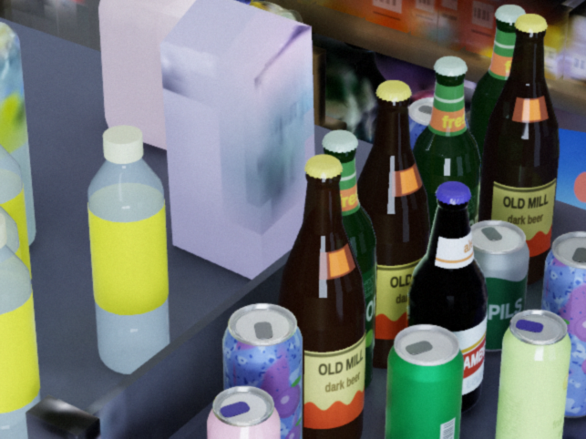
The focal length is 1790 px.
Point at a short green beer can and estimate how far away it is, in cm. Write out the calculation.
Pixel: (428, 367)
Endpoints: (387, 380), (462, 383)
Size in pixels = sqrt((462 - 387)^2 + (383 - 380)^2) = 75 px
Physical size ≈ 6.5 cm
Distance from the camera = focal length * physical size / size in pixels = 1790 * 6.5 / 75 = 155.1 cm
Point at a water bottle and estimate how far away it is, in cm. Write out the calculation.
Pixel: (132, 268)
Endpoints: (91, 251), (166, 246)
Size in pixels = sqrt((166 - 91)^2 + (251 - 246)^2) = 75 px
Physical size ≈ 6.8 cm
Distance from the camera = focal length * physical size / size in pixels = 1790 * 6.8 / 75 = 162.3 cm
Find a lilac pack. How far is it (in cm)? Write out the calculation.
Pixel: (251, 100)
Endpoints: (234, 0), (242, 274)
Size in pixels = sqrt((242 - 234)^2 + (274 - 0)^2) = 274 px
Physical size ≈ 28.1 cm
Distance from the camera = focal length * physical size / size in pixels = 1790 * 28.1 / 274 = 183.6 cm
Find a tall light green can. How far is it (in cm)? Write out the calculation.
Pixel: (547, 363)
Endpoints: (500, 372), (567, 378)
Size in pixels = sqrt((567 - 500)^2 + (378 - 372)^2) = 67 px
Physical size ≈ 5.7 cm
Distance from the camera = focal length * physical size / size in pixels = 1790 * 5.7 / 67 = 152.3 cm
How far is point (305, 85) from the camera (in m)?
1.777
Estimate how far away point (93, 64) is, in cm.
223.0
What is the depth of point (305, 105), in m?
1.789
